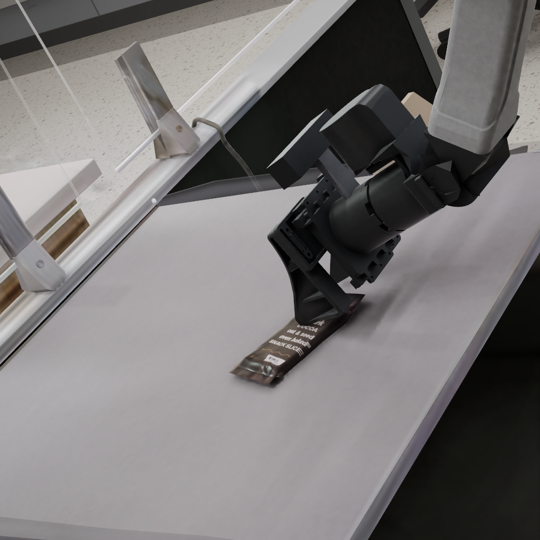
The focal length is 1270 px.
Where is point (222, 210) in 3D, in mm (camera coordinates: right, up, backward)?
(-61, 75, -1618)

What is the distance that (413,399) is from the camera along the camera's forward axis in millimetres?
1071

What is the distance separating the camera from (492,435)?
1.381 m

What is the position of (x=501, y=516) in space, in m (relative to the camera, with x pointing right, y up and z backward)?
(0.229, -0.244, -1.264)

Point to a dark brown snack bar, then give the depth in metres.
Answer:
(258, 362), 1.214 metres

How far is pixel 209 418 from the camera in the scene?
3.904 ft

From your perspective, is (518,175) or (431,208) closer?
(431,208)

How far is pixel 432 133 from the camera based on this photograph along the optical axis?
3.399 ft

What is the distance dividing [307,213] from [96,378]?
0.343 metres

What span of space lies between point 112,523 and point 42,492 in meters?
0.125

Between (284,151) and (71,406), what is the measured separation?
381 millimetres

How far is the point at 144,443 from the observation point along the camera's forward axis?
1.202m

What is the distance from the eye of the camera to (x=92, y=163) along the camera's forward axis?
87.56 inches

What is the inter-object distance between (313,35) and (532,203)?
2.841 feet

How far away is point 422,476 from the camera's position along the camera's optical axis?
1.372 m

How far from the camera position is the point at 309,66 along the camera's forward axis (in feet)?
6.827

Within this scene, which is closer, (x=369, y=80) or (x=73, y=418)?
(x=73, y=418)
